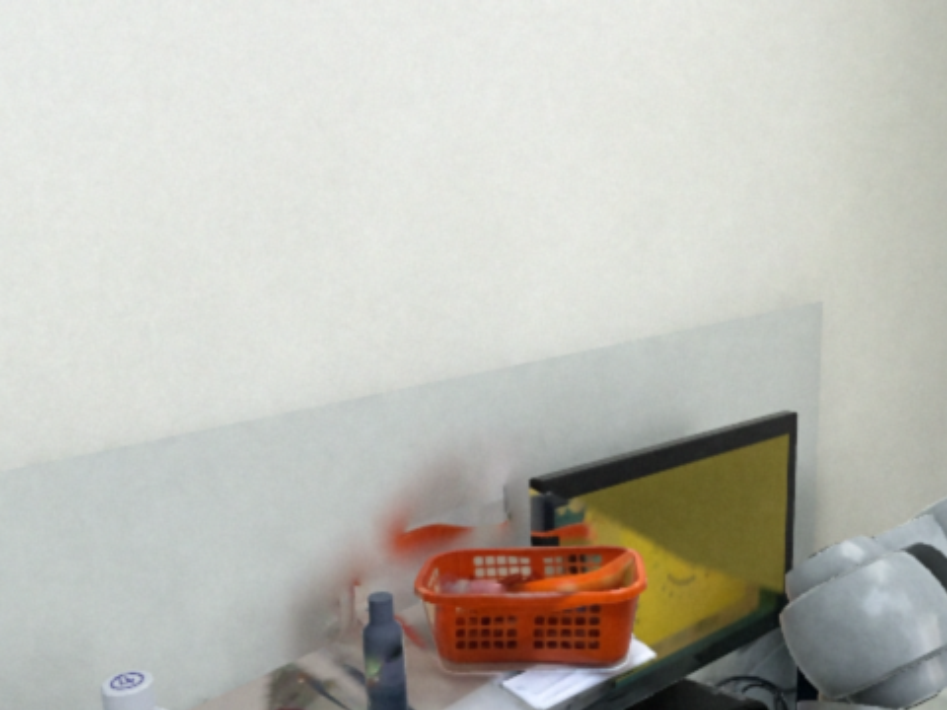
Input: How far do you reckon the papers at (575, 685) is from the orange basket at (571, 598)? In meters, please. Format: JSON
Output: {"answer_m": 0.069}
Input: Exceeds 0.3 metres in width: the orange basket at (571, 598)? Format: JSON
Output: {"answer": false}
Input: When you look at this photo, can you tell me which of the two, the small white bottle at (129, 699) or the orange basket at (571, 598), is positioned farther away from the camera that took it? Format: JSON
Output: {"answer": "orange basket"}
